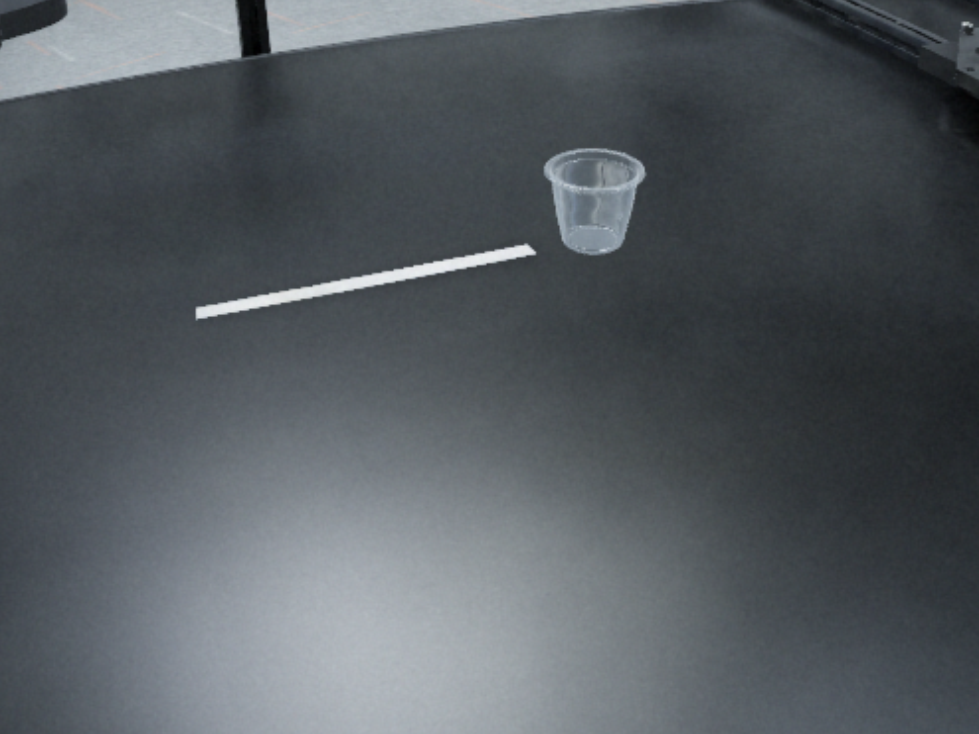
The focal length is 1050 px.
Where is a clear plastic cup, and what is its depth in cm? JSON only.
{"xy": [604, 194], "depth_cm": 43.1}
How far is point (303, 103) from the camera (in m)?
0.628
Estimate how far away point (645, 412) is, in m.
0.355
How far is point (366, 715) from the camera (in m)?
0.252
